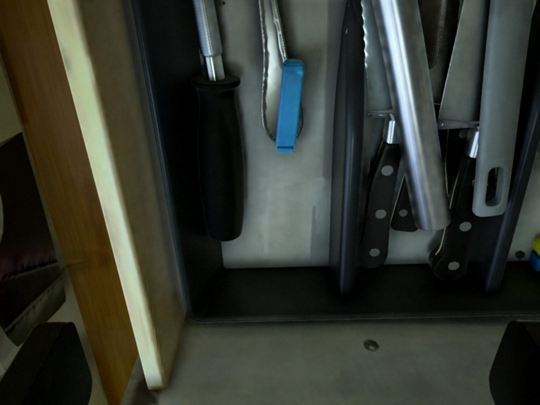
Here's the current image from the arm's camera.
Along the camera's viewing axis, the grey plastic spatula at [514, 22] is 21.9 cm out.
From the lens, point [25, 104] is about 100.6 cm away.
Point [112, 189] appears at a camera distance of 20.4 cm.
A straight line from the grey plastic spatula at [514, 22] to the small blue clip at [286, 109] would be 12.5 cm long.
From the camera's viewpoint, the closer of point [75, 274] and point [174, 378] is point [174, 378].
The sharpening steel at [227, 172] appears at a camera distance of 26.9 cm.
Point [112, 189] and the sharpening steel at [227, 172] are 8.1 cm apart.
